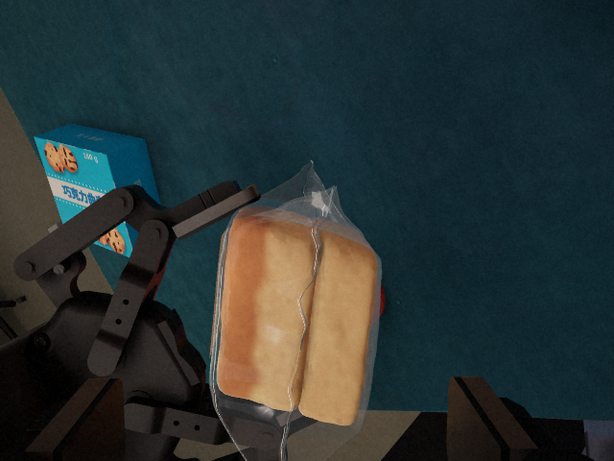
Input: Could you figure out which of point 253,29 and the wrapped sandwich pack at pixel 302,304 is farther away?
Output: point 253,29
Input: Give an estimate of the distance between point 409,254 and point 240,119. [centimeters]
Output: approximately 21.6 centimeters
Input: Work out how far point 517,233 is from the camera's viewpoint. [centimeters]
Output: approximately 47.8 centimeters
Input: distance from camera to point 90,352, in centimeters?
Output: approximately 25.8 centimeters
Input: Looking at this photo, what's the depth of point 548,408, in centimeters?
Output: approximately 53.1 centimeters
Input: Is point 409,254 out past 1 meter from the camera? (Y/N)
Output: N
